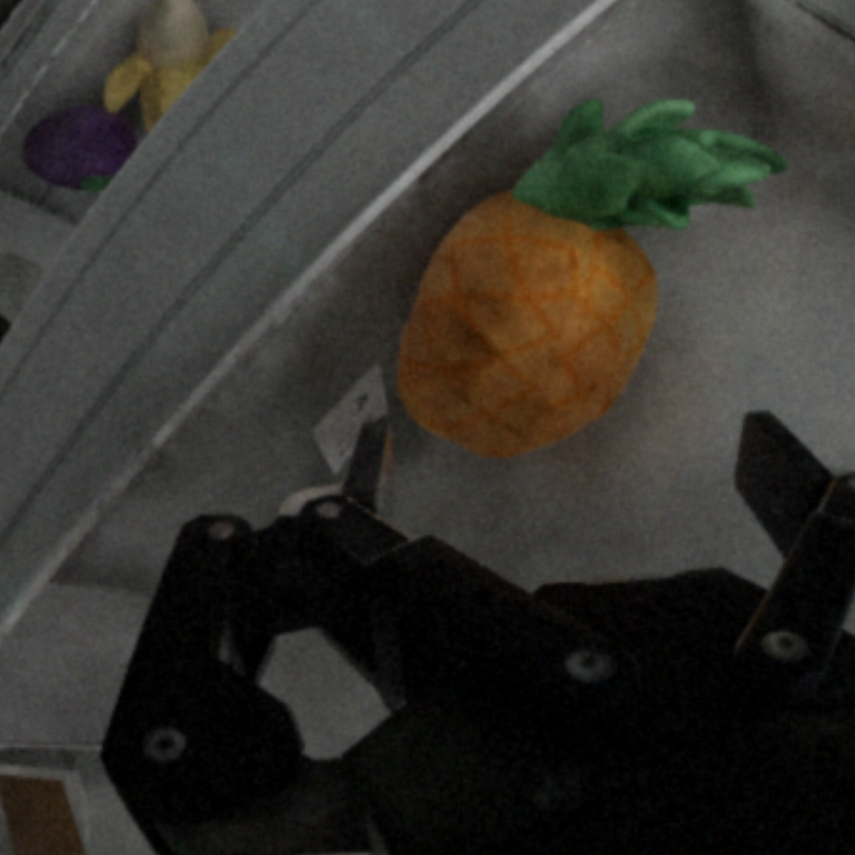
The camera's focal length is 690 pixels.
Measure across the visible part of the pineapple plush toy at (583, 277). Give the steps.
Physical span ≈ 6.8 cm
Opposite edges: (480, 202), (652, 328)
Apparent span = √((652 - 480)² + (328 - 202)²) = 213 px
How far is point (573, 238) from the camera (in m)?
0.189
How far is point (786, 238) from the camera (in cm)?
23.9
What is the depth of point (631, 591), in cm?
9.9
